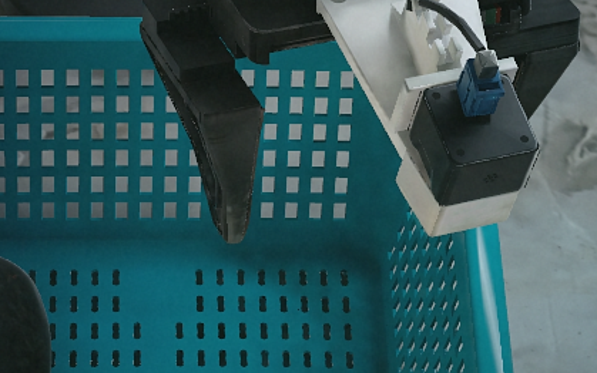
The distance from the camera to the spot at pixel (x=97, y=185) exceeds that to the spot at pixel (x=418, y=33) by 0.4 meters.
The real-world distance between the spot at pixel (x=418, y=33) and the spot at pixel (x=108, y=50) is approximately 0.3 meters.
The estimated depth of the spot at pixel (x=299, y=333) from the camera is 1.3 meters.
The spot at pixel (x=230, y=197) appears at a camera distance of 1.1 meters.
